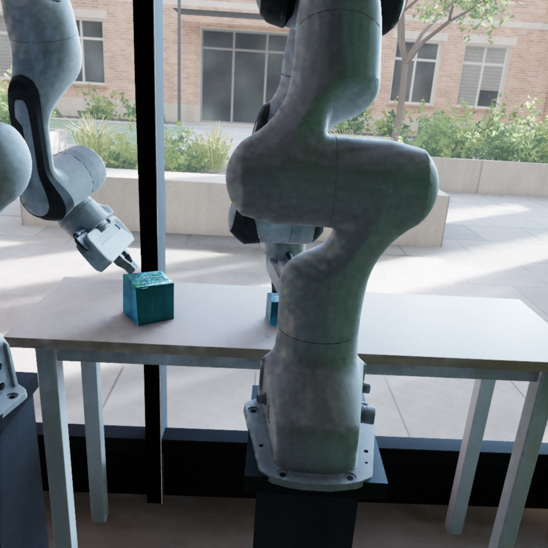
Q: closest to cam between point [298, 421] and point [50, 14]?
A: Point [298, 421]
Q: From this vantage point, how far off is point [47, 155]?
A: 36.6 inches
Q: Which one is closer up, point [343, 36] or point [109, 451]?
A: Point [343, 36]
